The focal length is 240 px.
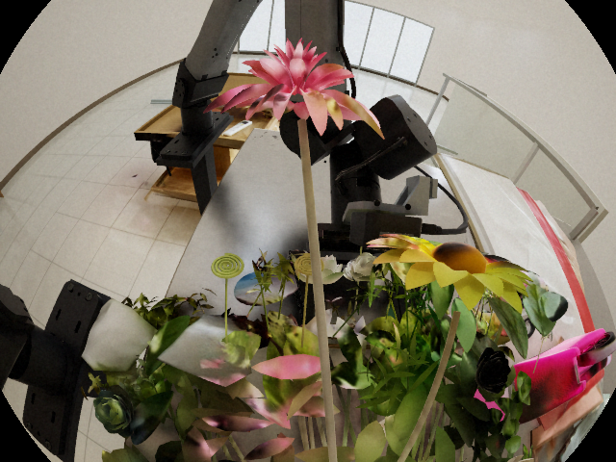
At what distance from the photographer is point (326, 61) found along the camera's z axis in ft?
0.613

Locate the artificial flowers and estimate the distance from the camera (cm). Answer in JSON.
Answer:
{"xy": [112, 348], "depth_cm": 15.1}

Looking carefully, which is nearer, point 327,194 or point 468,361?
point 468,361

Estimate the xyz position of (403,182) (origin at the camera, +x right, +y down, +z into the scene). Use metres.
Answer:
(0.185, -0.094, 0.429)

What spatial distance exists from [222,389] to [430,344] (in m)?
0.163

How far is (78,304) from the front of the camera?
0.165m

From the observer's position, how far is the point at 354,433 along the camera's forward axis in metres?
0.157

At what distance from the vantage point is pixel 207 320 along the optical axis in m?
0.175

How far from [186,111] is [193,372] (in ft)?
1.359

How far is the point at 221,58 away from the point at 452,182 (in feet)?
1.690

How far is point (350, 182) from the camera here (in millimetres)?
235

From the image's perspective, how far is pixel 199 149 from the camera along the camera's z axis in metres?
0.380

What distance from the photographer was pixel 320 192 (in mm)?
368

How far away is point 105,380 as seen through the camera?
0.586ft

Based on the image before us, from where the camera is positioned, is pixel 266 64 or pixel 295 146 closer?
pixel 266 64

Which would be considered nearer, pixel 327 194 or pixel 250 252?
pixel 250 252

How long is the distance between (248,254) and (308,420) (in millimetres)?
191

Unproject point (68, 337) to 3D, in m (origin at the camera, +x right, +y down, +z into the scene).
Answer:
(-0.249, 0.111, 0.139)
